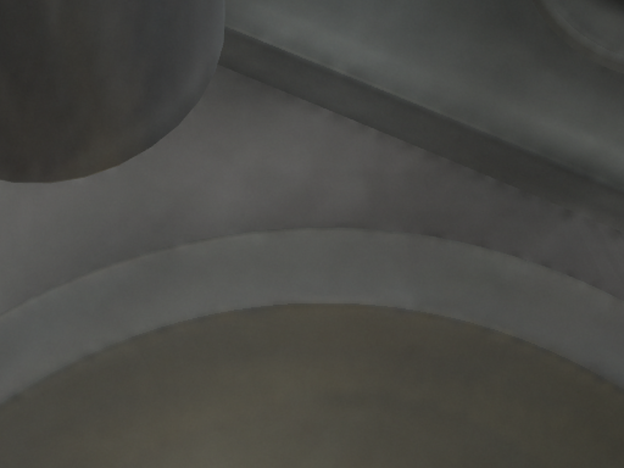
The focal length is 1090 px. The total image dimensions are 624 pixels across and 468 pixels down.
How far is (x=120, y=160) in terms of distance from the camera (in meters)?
0.054

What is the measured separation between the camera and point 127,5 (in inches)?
1.70

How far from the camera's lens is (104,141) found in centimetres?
5.1

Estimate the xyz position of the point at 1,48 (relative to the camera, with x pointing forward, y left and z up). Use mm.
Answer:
(42, 12, 7)

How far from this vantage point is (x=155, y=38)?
0.153 feet

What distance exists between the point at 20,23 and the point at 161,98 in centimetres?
1.1

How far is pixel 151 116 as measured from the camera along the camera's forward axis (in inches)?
2.04

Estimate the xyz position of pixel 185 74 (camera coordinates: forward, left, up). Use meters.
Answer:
(0.052, 0.006, 0.008)

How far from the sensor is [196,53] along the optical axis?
0.169ft

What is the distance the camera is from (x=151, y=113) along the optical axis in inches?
2.03

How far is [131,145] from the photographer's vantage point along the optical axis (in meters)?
0.053

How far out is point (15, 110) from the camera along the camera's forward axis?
47 millimetres

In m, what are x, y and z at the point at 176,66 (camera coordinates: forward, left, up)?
(0.050, 0.006, 0.008)
